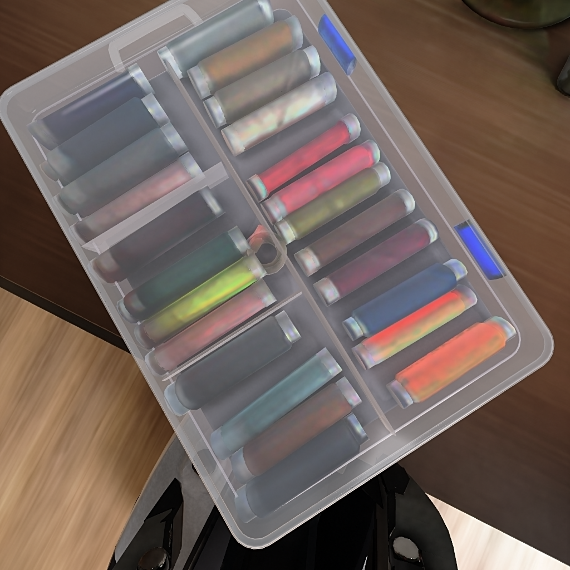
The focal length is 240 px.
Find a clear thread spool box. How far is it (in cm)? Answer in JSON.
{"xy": [299, 296], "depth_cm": 10.3}
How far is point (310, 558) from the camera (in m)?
0.49
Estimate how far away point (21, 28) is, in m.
0.17
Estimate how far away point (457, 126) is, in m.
0.16
